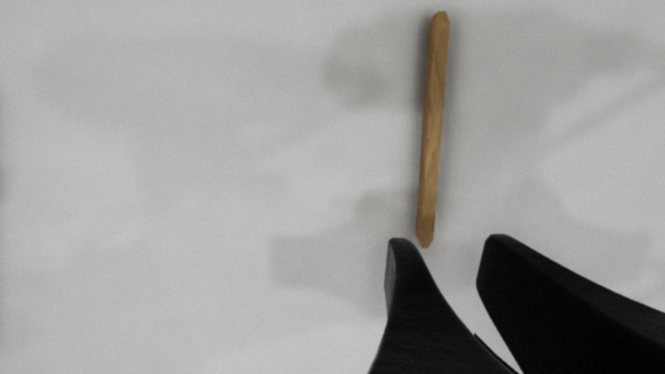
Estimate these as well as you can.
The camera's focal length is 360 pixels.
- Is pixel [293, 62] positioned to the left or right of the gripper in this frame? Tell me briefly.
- Left.
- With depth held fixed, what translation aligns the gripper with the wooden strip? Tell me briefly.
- 1 millimeter left and 24 millimeters up in the tool frame.
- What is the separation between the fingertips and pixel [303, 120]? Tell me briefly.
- approx 69 millimeters
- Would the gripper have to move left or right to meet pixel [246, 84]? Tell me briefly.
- The answer is left.
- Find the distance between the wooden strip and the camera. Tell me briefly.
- 128 millimeters, roughly.
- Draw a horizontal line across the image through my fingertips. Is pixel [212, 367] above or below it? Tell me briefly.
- In the image, pixel [212, 367] is below the fingertips.
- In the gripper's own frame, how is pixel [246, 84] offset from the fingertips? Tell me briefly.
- Go 67 millimeters left, 51 millimeters up and 36 millimeters forward.
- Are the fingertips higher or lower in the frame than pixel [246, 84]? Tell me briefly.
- In the frame, the fingertips appear lower than pixel [246, 84].
